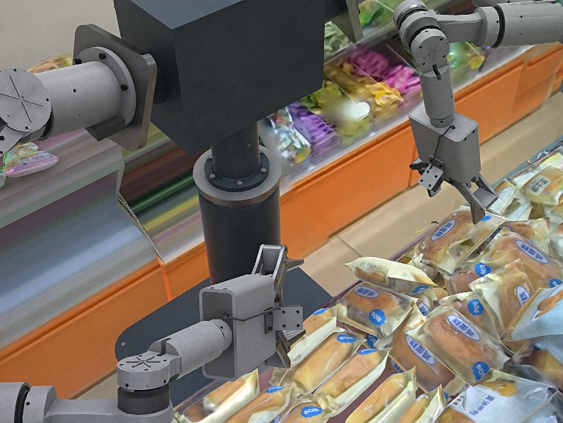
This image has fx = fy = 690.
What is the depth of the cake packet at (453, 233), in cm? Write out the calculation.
Real span ≈ 7.7 cm
Opposite edges: (441, 221), (471, 252)
Apparent span = sqrt((471 - 441)^2 + (252 - 221)^2) = 43 px
Depth = focal length * real span / apparent span = 690 * 7.7 / 43 = 123.6 cm
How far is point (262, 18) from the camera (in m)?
0.990
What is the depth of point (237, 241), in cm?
128.7
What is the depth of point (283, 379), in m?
1.076
